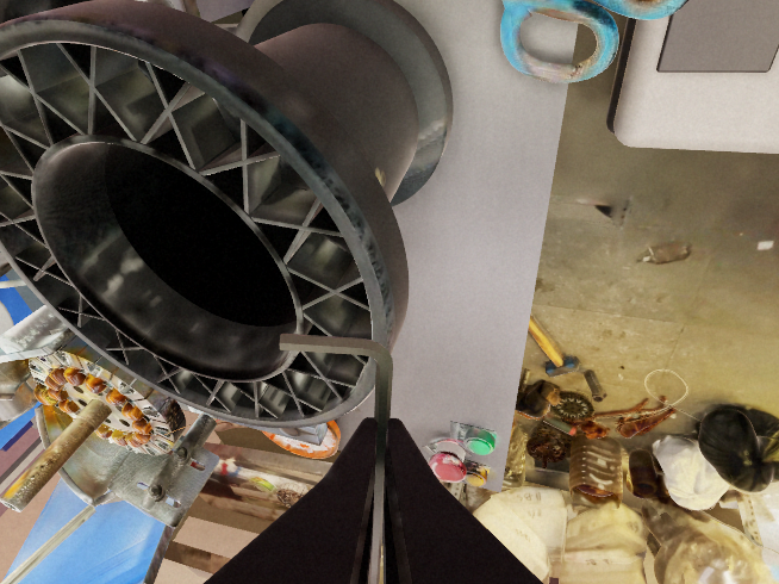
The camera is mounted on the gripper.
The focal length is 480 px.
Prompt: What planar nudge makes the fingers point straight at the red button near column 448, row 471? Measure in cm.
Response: It needs 6.1 centimetres to the right and 27.1 centimetres down.

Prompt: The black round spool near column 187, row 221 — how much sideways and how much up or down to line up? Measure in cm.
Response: It needs 9.7 centimetres to the left and 1.6 centimetres up.

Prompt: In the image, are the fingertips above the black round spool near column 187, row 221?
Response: No.

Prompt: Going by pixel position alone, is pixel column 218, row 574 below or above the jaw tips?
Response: In the photo, pixel column 218, row 574 is below the jaw tips.

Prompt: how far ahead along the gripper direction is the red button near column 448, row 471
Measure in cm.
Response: Still 26.7 centimetres.

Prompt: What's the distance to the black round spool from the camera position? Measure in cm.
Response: It's roughly 23.1 centimetres from the lens.

